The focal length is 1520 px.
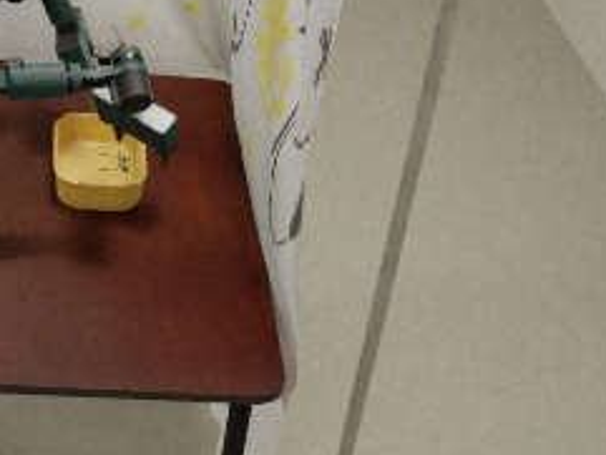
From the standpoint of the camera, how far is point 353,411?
91.94 inches

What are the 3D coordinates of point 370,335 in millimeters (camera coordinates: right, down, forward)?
(101, 161, 2253)

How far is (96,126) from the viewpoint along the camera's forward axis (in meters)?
2.855

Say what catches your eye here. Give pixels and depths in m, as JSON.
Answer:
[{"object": "yellow storage box", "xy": [89, 142], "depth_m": 2.866}]

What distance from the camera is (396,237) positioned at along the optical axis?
2.154 metres

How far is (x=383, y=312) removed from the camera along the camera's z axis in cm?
223.0

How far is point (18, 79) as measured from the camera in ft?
7.723

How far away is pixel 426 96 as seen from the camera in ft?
6.660

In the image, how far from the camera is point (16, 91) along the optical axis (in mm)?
2358

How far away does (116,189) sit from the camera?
2663mm
